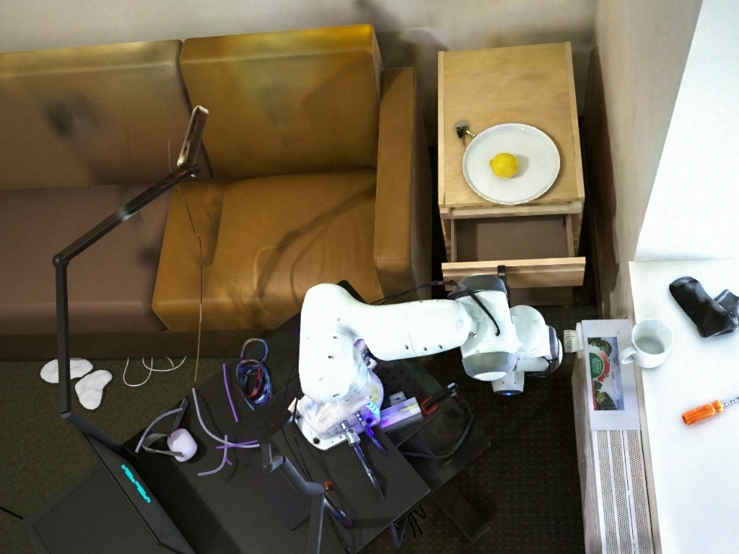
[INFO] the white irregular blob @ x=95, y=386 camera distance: 310 centimetres
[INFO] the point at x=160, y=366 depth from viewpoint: 312 centimetres
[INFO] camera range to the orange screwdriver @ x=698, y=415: 193 centimetres
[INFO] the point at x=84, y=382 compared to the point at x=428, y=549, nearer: the point at x=428, y=549
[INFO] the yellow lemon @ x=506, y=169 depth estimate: 232 centimetres
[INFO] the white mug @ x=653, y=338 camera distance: 204 centimetres
